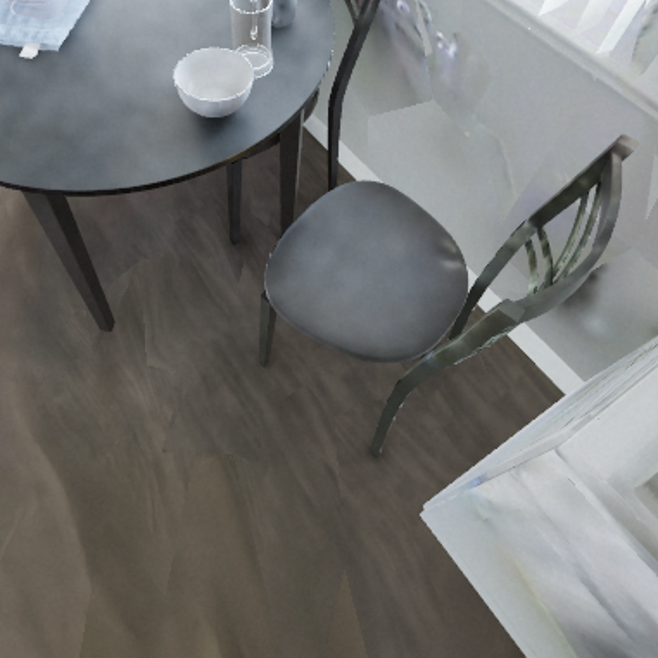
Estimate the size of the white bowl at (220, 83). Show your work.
True span ≈ 16.1 cm
Opposite edges: (174, 82), (252, 82)
Span in the image = 252 − 174 = 78 px
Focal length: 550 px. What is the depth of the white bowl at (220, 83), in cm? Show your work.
Depth = focal length × true span ÷ span in the image = 550 × 16.1 ÷ 78 = 113.5 cm
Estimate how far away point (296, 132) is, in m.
1.457
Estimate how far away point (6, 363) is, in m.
1.690
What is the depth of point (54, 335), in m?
1.734
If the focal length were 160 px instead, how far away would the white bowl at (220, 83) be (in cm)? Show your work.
Depth = focal length × true span ÷ span in the image = 160 × 16.1 ÷ 78 = 33.0 cm
